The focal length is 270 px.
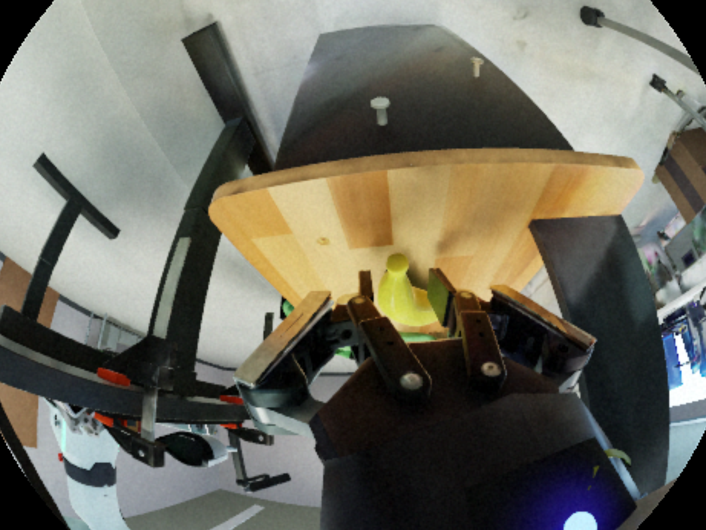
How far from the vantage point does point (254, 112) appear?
2.040 feet

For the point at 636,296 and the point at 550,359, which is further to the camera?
the point at 636,296

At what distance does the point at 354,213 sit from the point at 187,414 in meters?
0.300

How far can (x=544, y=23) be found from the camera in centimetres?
34.8

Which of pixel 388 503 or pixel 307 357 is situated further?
pixel 307 357

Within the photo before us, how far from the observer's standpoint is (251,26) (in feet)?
1.351

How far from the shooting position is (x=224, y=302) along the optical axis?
186.5 centimetres

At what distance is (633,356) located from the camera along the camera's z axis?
0.093 metres

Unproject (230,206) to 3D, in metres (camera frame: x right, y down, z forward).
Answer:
(-0.068, -0.032, 0.137)

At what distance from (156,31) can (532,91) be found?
3.283 ft

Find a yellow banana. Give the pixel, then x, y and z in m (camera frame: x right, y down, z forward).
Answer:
[389,297], at (0.025, 0.023, 0.186)

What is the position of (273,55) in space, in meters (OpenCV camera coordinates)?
(-0.189, -0.492, 0.487)

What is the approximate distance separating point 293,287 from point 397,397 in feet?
0.573

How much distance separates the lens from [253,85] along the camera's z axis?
551mm

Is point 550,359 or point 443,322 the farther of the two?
point 443,322

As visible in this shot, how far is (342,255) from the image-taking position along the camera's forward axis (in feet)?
0.608

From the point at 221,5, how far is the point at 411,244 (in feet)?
2.191

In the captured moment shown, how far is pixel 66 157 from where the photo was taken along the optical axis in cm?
58.1
